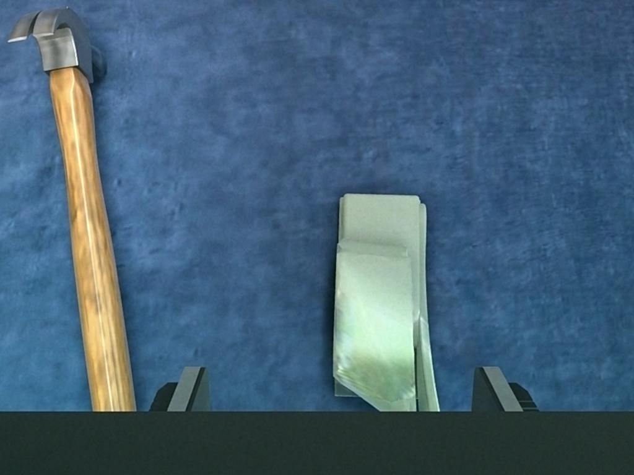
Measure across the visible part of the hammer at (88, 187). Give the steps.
Physical size ~ 18.5 cm
Edge pixels: (47, 9), (132, 377)
Size in the image = sqrt((132 - 47)**2 + (377 - 9)**2) = 378 px
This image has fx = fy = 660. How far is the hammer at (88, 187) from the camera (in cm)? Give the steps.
Distance from the camera = focal length * physical size / size in the image = 660 * 18.5 / 378 = 32.3 cm
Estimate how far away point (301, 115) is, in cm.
39.6
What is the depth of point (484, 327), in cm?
36.0
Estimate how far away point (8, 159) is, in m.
0.39
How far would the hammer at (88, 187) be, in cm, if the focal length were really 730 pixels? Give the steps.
Distance from the camera = focal length * physical size / size in the image = 730 * 18.5 / 378 = 35.7 cm
